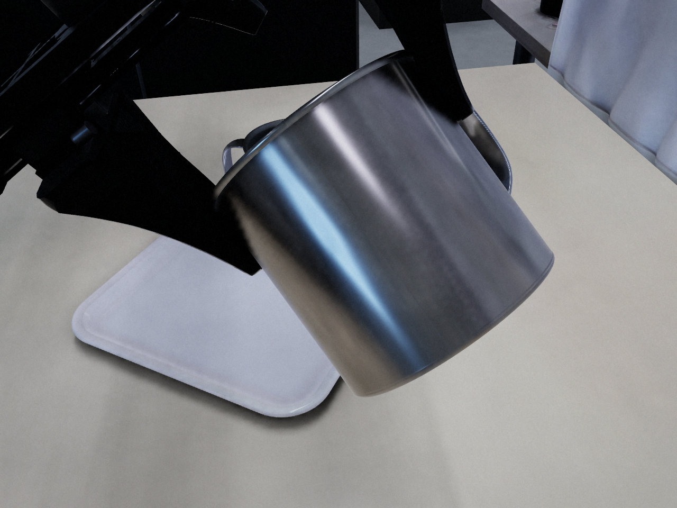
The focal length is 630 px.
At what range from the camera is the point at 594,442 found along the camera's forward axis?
14.25 inches

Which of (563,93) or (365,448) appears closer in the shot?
(365,448)

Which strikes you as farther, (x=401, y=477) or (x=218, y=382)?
(x=218, y=382)

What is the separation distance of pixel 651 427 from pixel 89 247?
0.43 meters

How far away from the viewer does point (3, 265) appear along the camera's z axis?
506mm

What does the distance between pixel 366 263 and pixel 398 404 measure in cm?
23.7

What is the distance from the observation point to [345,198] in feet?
0.55

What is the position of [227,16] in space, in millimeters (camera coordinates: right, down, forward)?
(-79, -170, 450)

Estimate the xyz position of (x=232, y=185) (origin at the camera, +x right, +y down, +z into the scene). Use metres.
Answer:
(-0.030, -0.020, 0.181)

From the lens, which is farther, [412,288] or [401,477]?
[401,477]

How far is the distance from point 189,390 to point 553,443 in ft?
0.73

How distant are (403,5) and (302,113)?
38 millimetres

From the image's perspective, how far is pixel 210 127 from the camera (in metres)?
0.69

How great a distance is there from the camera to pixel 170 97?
2.475 ft

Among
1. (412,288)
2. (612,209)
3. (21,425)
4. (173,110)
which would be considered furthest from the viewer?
(173,110)

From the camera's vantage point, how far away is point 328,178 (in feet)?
0.55

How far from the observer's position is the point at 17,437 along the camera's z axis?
1.229ft

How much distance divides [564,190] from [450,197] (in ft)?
1.44

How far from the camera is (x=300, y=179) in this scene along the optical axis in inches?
6.69

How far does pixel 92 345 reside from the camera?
41.8 centimetres

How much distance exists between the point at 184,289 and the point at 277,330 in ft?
0.28

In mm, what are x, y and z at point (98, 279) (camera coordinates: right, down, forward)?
(-187, 20, 489)

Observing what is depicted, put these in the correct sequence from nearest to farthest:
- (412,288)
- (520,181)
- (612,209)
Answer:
(412,288) < (612,209) < (520,181)
